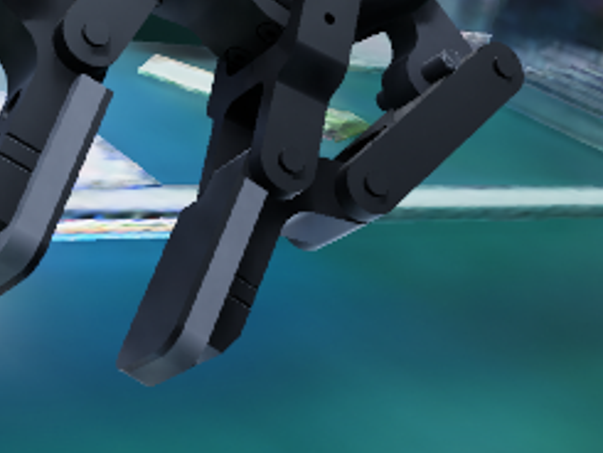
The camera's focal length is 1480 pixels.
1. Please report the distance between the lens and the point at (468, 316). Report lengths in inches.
The depth of the point at (468, 316) is 42.5 inches.
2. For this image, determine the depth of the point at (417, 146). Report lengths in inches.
As far as I can tell, the point at (417, 146) is 11.6 inches from the camera.
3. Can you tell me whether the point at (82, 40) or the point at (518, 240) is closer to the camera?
Of the point at (82, 40) and the point at (518, 240), the lower depth value goes to the point at (82, 40).
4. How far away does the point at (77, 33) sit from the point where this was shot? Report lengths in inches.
The z-distance from the camera to the point at (77, 33) is 10.2 inches.
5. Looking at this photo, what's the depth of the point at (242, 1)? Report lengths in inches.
The point at (242, 1) is at a depth of 11.3 inches.
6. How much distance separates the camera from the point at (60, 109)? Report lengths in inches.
The range from the camera to the point at (60, 109) is 10.1 inches.
